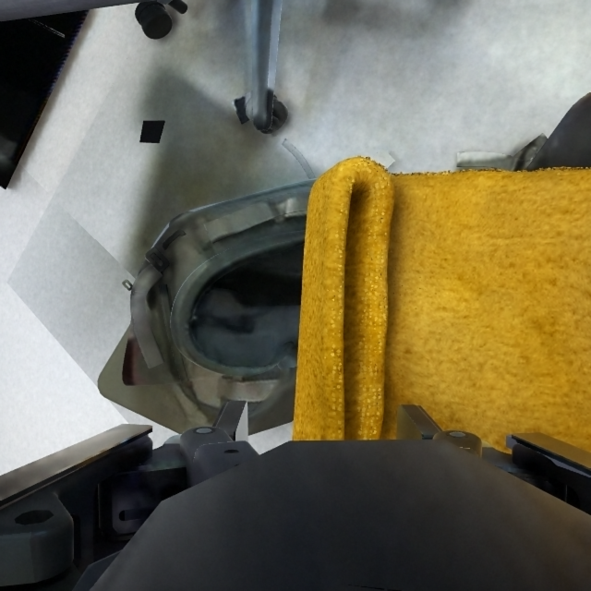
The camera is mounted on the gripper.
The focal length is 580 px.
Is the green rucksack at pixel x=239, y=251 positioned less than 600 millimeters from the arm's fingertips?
yes

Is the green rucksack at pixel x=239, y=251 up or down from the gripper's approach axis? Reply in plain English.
The gripper should go up.

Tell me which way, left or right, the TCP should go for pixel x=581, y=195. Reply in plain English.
right

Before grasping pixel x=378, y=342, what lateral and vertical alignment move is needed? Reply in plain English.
That's 23 millimeters right and 26 millimeters up.

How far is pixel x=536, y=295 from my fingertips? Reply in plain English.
Pixel x=536, y=295 is 92 millimeters away.

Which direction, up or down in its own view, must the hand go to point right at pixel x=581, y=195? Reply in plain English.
Shift up, then it points at pixel x=581, y=195.

